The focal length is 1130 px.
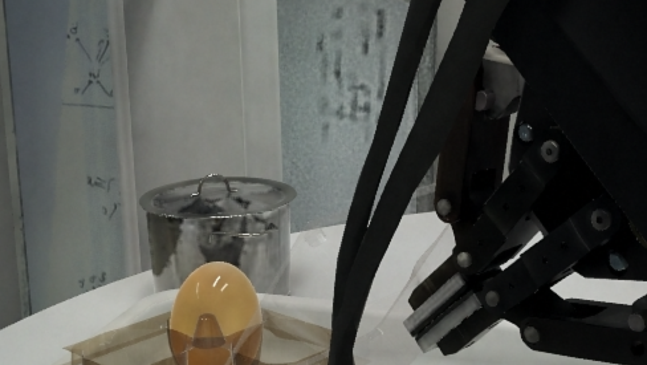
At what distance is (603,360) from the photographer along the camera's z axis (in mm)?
355

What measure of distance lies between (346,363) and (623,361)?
122 millimetres

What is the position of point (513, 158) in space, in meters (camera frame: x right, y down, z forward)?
(0.062, -0.008, 0.366)

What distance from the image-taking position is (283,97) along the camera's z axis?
133.3 centimetres

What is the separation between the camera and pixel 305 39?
1.307 meters

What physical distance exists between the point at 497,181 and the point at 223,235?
0.306 metres

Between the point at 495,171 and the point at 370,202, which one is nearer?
the point at 370,202

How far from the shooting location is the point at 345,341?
26.2 centimetres

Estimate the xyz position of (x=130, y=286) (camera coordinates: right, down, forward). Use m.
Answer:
(-0.129, 0.069, 0.761)

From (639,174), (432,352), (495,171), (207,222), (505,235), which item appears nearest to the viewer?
(639,174)

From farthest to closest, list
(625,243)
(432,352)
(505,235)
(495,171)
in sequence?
(432,352), (495,171), (505,235), (625,243)

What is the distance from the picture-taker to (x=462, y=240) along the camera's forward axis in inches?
15.20

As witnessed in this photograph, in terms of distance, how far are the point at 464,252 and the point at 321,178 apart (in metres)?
0.944

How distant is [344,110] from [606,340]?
0.958 meters

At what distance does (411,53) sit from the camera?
0.237 meters

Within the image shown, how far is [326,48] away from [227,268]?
777 millimetres

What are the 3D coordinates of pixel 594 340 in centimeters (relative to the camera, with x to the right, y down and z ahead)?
(8.6, 5.0, 35.6)

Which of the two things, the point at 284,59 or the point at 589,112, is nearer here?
the point at 589,112

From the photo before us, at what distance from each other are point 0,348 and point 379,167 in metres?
0.469

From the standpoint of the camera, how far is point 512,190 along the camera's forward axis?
0.361 metres

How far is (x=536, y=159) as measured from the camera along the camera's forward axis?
1.146ft

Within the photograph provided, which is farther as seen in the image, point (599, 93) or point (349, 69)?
point (349, 69)

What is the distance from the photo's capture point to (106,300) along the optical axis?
734 millimetres
